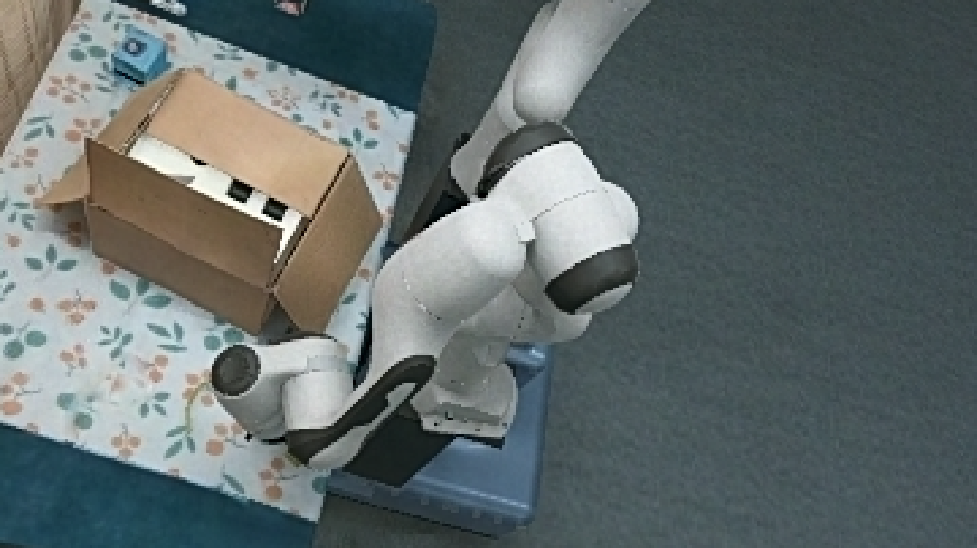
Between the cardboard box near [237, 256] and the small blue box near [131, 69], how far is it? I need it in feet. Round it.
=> The distance is about 2 ft.
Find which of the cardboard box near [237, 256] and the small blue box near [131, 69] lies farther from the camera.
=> The small blue box is the farther one.
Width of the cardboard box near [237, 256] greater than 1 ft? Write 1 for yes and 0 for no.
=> 1
